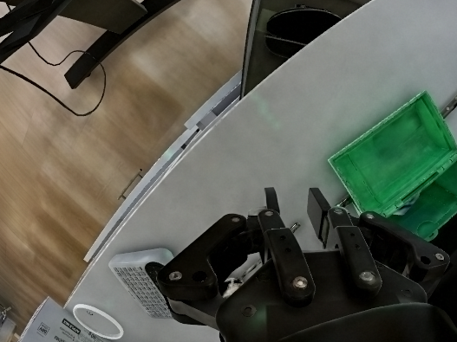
In the camera picture, the vertical way to aim at the green container at <427, 147> is up.
In the camera picture, the vertical way to aim at the spot at <379, 27> is up.
Projected onto the approach axis, the distance from the fingertips to the green container at <427, 147> comes to 0.065 m.
Projected onto the approach axis, the distance from the fingertips to the spot at <451, 183> comes to 0.051 m.
Ignoring sideways offset, the spot at <379, 27> is ahead of the fingertips along the tool axis by 0.078 m.
Laterally, the green container at <427, 147> lies away from the gripper tips by 0.178 m right.
To bring the tool in line with the spot at <451, 183>, nudge it right.
